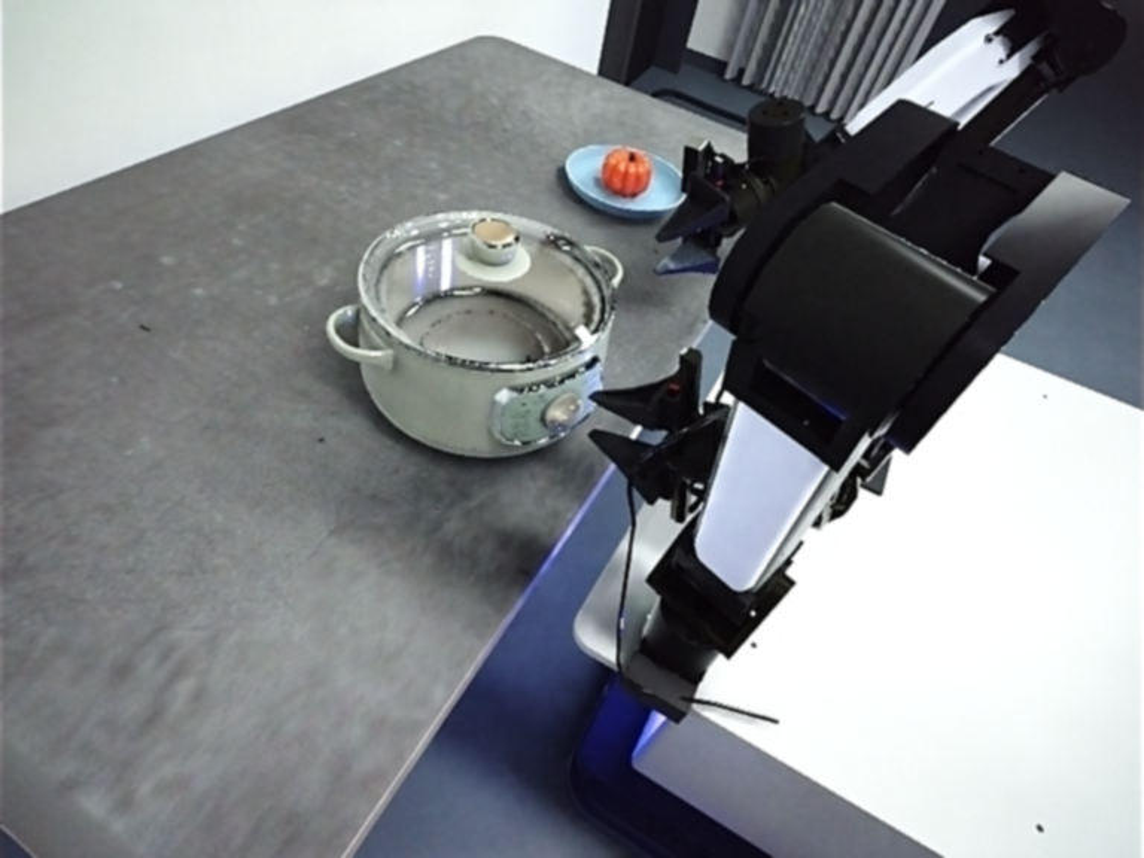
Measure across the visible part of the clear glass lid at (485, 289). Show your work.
True span ≈ 23.3 cm
Opposite edges: (359, 289), (615, 289)
Span in the image = 615 - 359 = 256 px
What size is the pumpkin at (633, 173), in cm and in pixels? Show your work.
True span ≈ 7.9 cm
Opposite edges: (600, 173), (652, 173)
Span in the image = 652 - 600 = 52 px
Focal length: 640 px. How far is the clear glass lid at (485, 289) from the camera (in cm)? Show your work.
Depth = focal length × true span / span in the image = 640 × 23.3 / 256 = 58.2 cm
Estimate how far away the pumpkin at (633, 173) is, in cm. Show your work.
Depth = focal length × true span / span in the image = 640 × 7.9 / 52 = 97.2 cm
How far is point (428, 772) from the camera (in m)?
1.114
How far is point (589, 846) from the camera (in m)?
1.081
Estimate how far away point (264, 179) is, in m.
0.884
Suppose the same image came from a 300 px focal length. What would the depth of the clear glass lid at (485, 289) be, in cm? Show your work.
Depth = focal length × true span / span in the image = 300 × 23.3 / 256 = 27.3 cm
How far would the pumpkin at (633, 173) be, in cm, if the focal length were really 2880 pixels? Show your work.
Depth = focal length × true span / span in the image = 2880 × 7.9 / 52 = 437.5 cm
